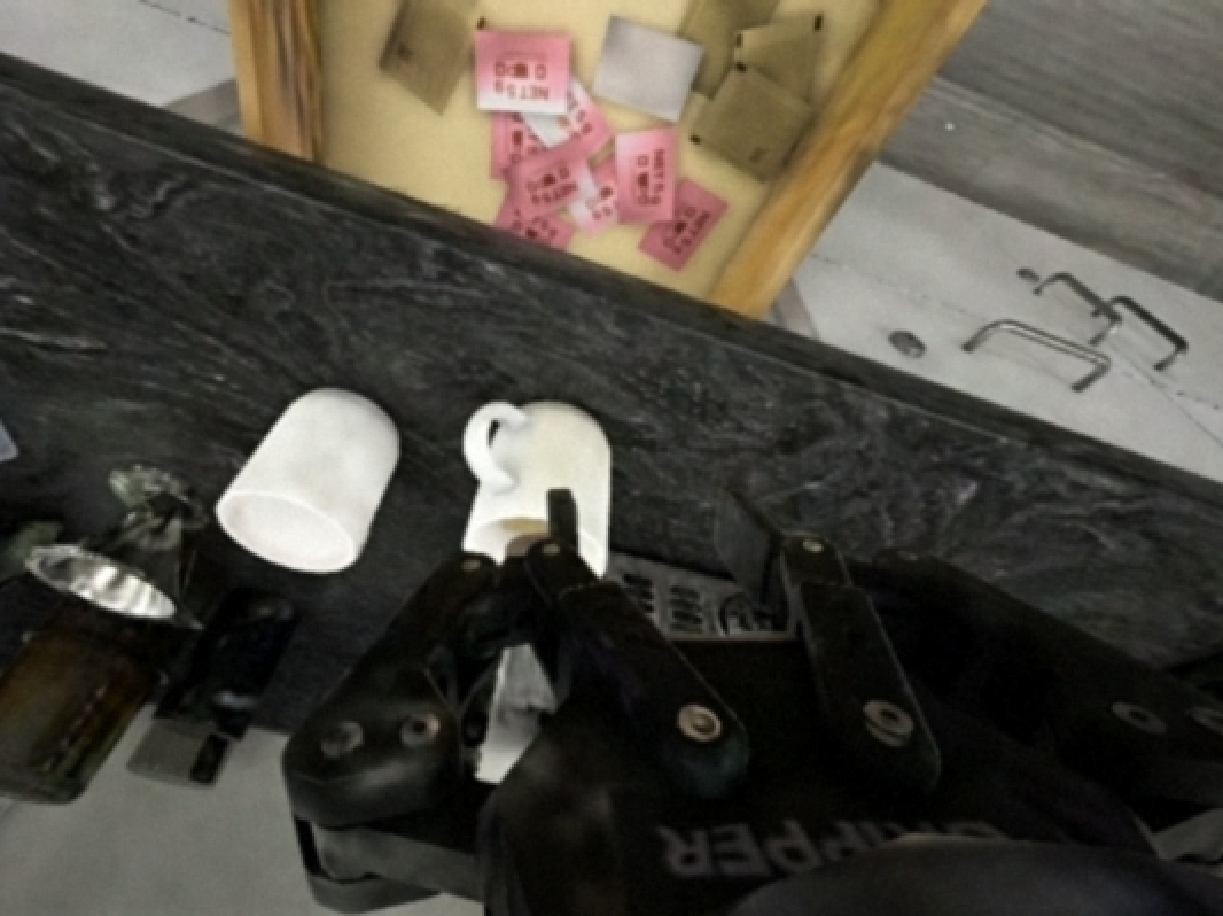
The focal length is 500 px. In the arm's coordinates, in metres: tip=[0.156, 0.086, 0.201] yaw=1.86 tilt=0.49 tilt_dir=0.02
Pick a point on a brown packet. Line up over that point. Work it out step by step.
Brown packet: at (414, 60)
Spot straight below the gripper: (639, 300)
Gap right in the picture ≈ -0.150 m
Gap up in the picture ≈ 0.078 m
Picture right, in the arm's axes = (cos(yaw), sin(yaw)) = (cos(1.86), sin(1.86)) = (-0.285, 0.958)
Picture up, in the arm's axes = (-sin(yaw), cos(yaw)) = (-0.958, -0.285)
Move = gap right × picture right + gap up × picture up = -0.150 × (-0.285, 0.958) + 0.078 × (-0.958, -0.285) = (-0.032, -0.166) m
New position = tip + move = (0.156, 0.086) + (-0.032, -0.166) = (0.124, -0.080) m
Length of the move = √((-0.032)² + (-0.166)²) = 0.169 m
Lined up already (within 0.02 m)? 0.169 ≥ 0.02, so no
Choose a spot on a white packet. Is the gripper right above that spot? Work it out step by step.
White packet: at (652, 76)
Spot straight below the gripper: (639, 300)
Gap right in the picture ≈ -0.001 m
Gap up in the picture ≈ 0.072 m
Picture right, in the arm's axes = (cos(yaw), sin(yaw)) = (cos(1.86), sin(1.86)) = (-0.285, 0.958)
Picture up, in the arm's axes = (-sin(yaw), cos(yaw)) = (-0.958, -0.285)
Move = gap right × picture right + gap up × picture up = -0.001 × (-0.285, 0.958) + 0.072 × (-0.958, -0.285) = (-0.069, -0.021) m
New position = tip + move = (0.156, 0.086) + (-0.069, -0.021) = (0.087, 0.065) m
Length of the move = √((-0.069)² + (-0.021)²) = 0.072 m
Lined up (within 0.02 m)? 0.072 ≥ 0.02, so no
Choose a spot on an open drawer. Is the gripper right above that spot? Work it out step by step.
Open drawer: at (760, 260)
Spot straight below the gripper: (639, 300)
Gap right in the picture ≈ 0.081 m
Gap up in the picture ≈ -0.016 m, ignoring height (the point only appears above the landing spot because of the viewpoint)
Picture right, in the arm's axes = (cos(yaw), sin(yaw)) = (cos(1.86), sin(1.86)) = (-0.285, 0.958)
Picture up, in the arm's axes = (-sin(yaw), cos(yaw)) = (-0.958, -0.285)
Move = gap right × picture right + gap up × picture up = 0.081 × (-0.285, 0.958) + (-0.016) × (-0.958, -0.285) = (-0.008, 0.082) m
New position = tip + move = (0.156, 0.086) + (-0.008, 0.082) = (0.148, 0.168) m
Length of the move = √((-0.008)² + 0.082²) = 0.082 m
Lined up (within 0.02 m)? 0.082 ≥ 0.02, so no
